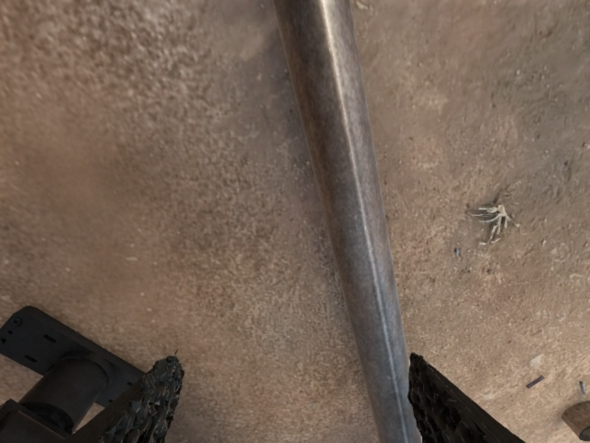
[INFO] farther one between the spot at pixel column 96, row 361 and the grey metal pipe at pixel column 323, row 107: The spot at pixel column 96, row 361
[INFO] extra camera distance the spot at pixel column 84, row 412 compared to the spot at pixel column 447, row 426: 0.190 m
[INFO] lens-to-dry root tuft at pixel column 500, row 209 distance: 0.271 m
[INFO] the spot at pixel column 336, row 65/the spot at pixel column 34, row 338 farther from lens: The spot at pixel column 34, row 338
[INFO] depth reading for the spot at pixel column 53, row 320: 0.285 m
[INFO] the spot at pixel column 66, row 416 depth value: 0.246 m
